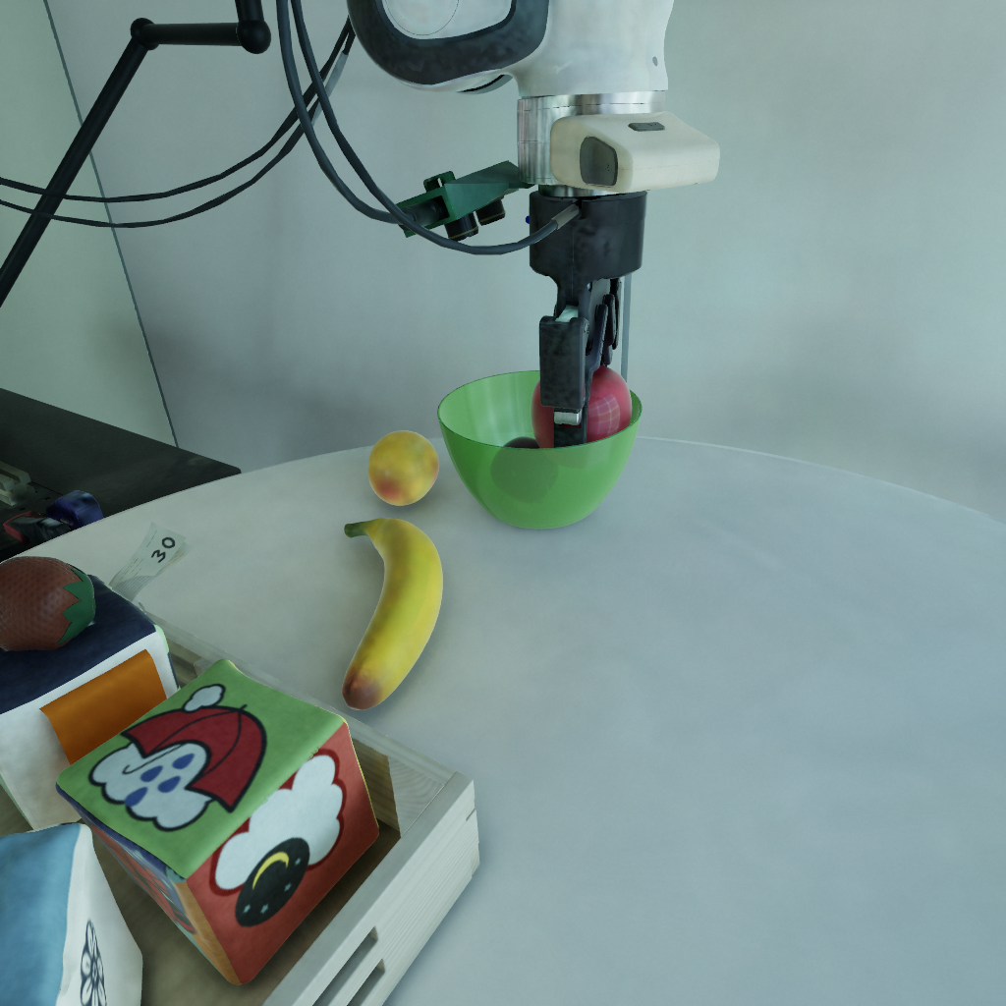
Which is nearest the camera out of the yellow banana seen at <399, 613> and the colorful block seen at <241, 825>? Answer in a sentence. Of the yellow banana seen at <399, 613> and the colorful block seen at <241, 825>, nearest the camera position is the colorful block.
Teleop here, how wide is the colorful block seen at <241, 825> so I can set the jaws? No need to be exact. Answer in a sentence. Edge to edge, the colorful block seen at <241, 825> spans 9 cm.
For a two-finger grasp, how wide is the yellow orange fruit seen at <400, 465>? No need to be exact. Answer in a sentence. Width-wise, the yellow orange fruit seen at <400, 465> comes in at 6 cm.
How far away from the viewer does the strawberry seen at <64, 606> sit? No need to be exact. Answer in a sentence. The strawberry seen at <64, 606> appears at a camera distance of 32 cm.
I need the actual distance from the green bowl seen at <495, 402> to the yellow orange fruit seen at <400, 465>, not the on-screen one. No need to be exact. Reply in plain English. Straight-line distance, the green bowl seen at <495, 402> to the yellow orange fruit seen at <400, 465>: 10 cm.
